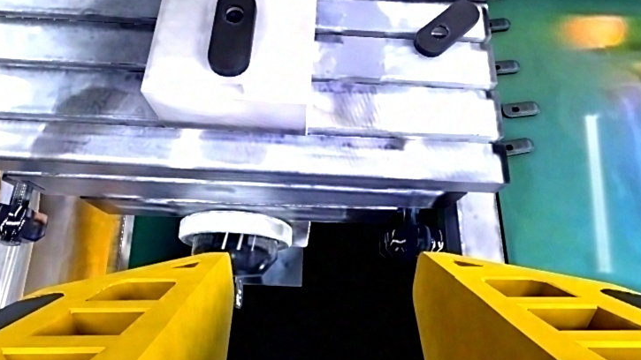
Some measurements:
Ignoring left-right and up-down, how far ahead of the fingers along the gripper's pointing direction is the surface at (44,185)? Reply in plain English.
The fingertips would draw even with the surface at (44,185) after a forward move of 5.1 in.
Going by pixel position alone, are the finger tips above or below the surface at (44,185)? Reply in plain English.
The finger tips appear below the surface at (44,185) in the shot.
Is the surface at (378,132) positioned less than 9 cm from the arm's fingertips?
No.
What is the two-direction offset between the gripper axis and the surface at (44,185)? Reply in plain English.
To line the gripper up with the surface at (44,185) in its own frame, it should move 6.6 in left and 1.6 in down.
